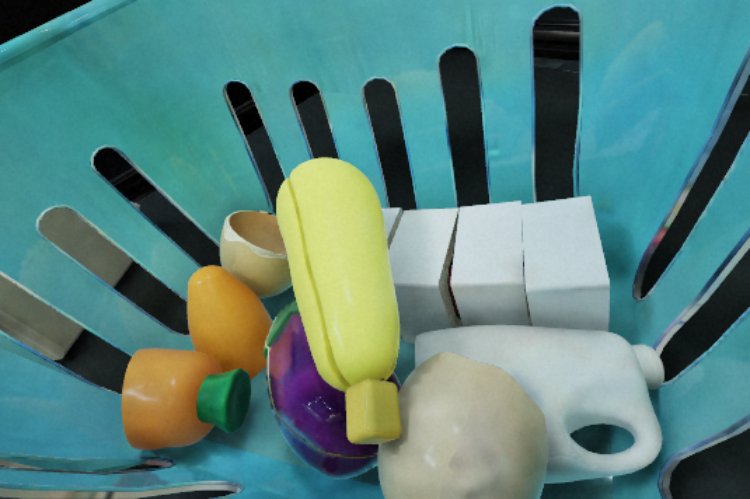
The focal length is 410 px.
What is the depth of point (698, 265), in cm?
10.4
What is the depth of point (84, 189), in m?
0.161
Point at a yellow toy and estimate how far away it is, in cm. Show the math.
Position in the image: (332, 269)
Opposite edges: (300, 312), (395, 290)
Size in pixels = √((395 − 300)² + (312 − 290)²) = 98 px
Actual size ≈ 2.5 cm
Distance from the camera = focal length × actual size / size in pixels = 410 × 2.5 / 98 = 10.5 cm
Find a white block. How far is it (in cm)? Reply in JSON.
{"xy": [571, 283], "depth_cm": 11.0}
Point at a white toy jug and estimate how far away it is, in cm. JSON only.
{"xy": [579, 391], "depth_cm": 10.5}
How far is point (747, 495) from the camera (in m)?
0.100
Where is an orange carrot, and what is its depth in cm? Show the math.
Position in the image: (170, 395)
Opposite edges: (186, 350), (186, 445)
Size in pixels = 445 − 350 = 95 px
Actual size ≈ 3.2 cm
Distance from the camera = focal length × actual size / size in pixels = 410 × 3.2 / 95 = 13.8 cm
